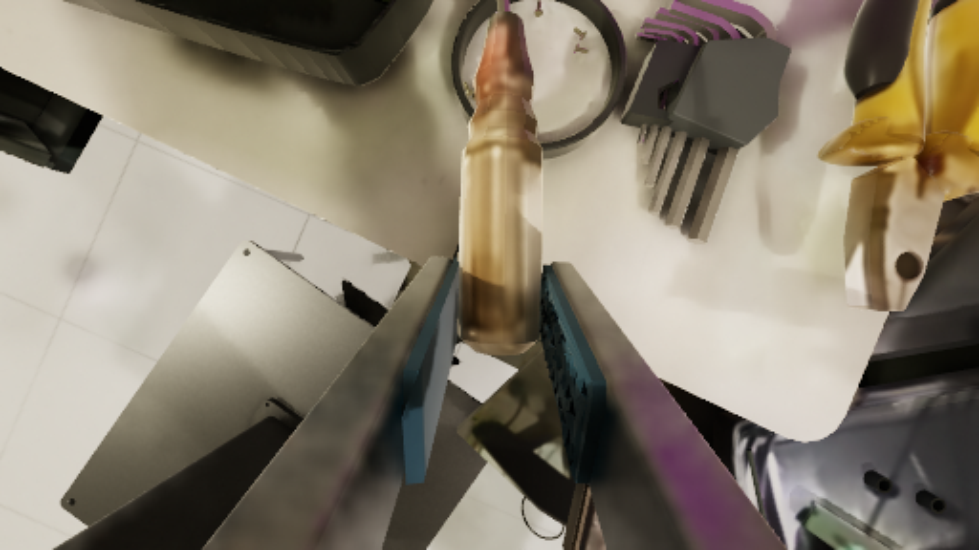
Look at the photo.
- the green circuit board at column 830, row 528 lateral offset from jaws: right by 20.6 centimetres
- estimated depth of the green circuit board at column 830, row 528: 20.5 centimetres
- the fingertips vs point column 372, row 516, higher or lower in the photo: higher
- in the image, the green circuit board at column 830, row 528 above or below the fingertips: below
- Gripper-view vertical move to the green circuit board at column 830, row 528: down
